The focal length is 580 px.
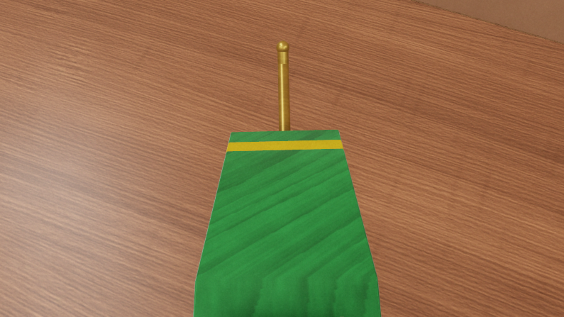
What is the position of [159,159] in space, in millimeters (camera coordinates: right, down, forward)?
(-86, 1, 411)

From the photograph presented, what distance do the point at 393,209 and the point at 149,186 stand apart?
0.165m

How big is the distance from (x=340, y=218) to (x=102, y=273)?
0.303 meters

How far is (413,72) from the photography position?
0.439 metres

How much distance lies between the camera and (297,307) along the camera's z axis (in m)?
0.085

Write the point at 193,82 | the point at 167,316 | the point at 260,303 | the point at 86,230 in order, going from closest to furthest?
the point at 260,303 < the point at 167,316 < the point at 86,230 < the point at 193,82

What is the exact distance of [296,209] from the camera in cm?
10.7

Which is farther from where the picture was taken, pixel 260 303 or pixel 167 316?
pixel 167 316

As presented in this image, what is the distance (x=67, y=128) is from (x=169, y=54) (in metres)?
0.097

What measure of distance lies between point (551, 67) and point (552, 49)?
0.059 feet

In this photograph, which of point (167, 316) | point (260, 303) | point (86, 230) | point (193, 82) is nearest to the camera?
point (260, 303)

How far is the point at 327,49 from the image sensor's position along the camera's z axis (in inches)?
17.84

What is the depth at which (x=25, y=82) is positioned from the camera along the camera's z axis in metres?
0.449

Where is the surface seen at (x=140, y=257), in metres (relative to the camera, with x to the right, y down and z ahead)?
(-0.091, 0.063, 0.377)

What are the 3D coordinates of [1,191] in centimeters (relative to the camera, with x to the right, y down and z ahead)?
(-19.5, 2.3, 40.4)

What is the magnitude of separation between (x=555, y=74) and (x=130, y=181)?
0.318 metres

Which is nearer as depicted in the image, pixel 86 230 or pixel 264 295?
pixel 264 295

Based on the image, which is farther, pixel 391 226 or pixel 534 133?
pixel 534 133

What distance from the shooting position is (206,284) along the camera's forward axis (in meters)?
0.087

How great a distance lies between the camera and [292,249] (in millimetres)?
94

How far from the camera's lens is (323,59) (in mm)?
448

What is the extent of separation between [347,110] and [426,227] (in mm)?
103

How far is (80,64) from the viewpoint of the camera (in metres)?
0.456
